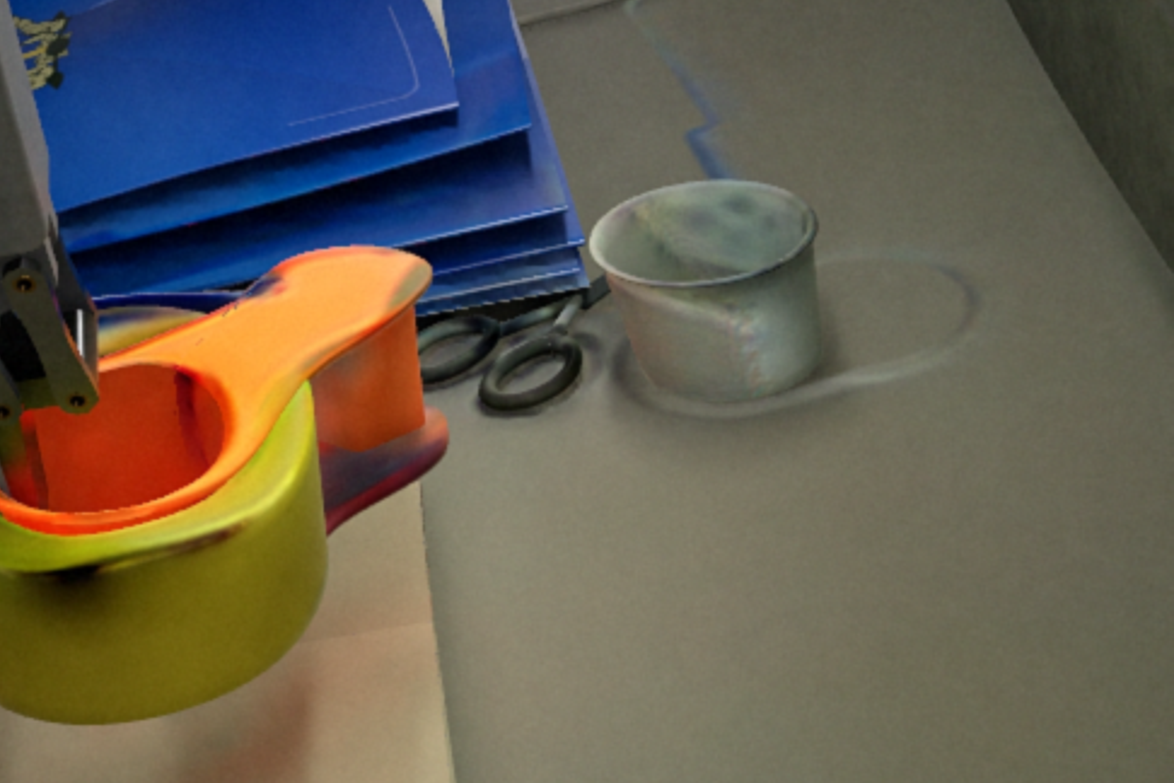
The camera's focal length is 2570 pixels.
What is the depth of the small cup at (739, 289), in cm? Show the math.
True size ≈ 7.2 cm
Edge pixels: (614, 295), (818, 286)
Size in pixels = √((818 − 614)² + (295 − 286)²) = 204 px
Distance from the camera = focal length × true size / size in pixels = 2570 × 7.2 / 204 = 90.7 cm
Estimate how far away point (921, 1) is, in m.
1.152
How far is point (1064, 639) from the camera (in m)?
0.780
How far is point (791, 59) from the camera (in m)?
1.128
